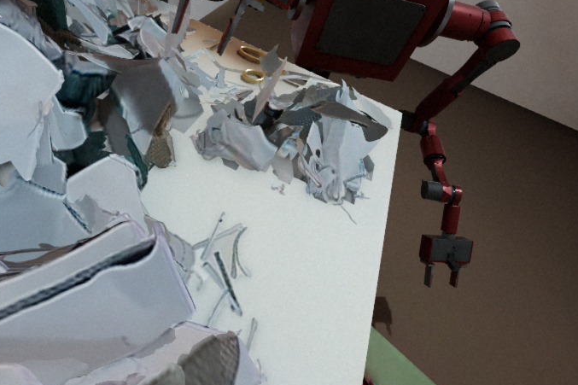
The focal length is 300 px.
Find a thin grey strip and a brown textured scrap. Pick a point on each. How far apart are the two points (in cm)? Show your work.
Thin grey strip: at (243, 228), depth ~ 38.8 cm
Brown textured scrap: at (161, 152), depth ~ 42.3 cm
Offset in the image plane ~ 15.3 cm
Depth offset = 42.3 - 38.8 = 3.5 cm
Distance = sqrt(offset in the image plane**2 + depth offset**2) = sqrt(15.3**2 + 3.5**2) = 15.7 cm
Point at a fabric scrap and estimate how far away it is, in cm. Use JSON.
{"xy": [111, 51], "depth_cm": 43.9}
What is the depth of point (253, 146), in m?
0.434
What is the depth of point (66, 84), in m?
0.347
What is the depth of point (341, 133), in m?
0.435
